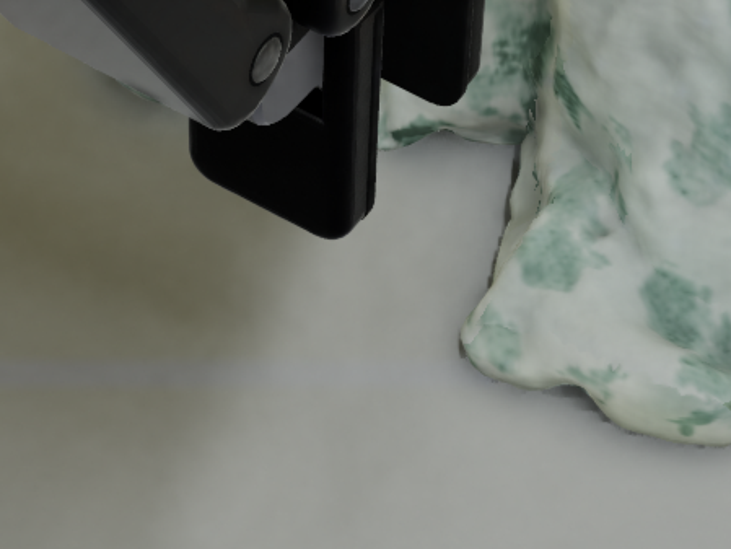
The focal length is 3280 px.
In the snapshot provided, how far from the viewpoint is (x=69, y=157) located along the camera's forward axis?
0.65 meters

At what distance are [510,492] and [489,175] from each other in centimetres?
7.4

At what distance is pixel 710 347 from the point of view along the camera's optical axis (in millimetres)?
601

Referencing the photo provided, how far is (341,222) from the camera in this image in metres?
0.37

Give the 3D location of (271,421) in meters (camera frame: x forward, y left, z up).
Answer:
(0.606, 0.017, -0.027)

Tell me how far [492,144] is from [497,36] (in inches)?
1.24

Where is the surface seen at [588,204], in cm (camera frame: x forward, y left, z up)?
(60.9, -4.1, 1.3)

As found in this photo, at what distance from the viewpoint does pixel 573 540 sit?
0.59 metres

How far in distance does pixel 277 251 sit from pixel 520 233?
1.88 inches

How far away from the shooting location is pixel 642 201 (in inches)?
23.60

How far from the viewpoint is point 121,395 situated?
0.61 meters

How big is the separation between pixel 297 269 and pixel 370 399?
0.110 feet

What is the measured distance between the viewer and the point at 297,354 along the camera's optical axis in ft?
2.02

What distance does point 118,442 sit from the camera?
604 millimetres

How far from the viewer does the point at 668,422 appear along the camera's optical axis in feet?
1.96

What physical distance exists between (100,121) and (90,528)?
9.6cm

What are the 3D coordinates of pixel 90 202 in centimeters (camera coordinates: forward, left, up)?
(63.8, 5.3, 1.4)

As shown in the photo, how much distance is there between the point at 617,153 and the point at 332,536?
0.288 feet
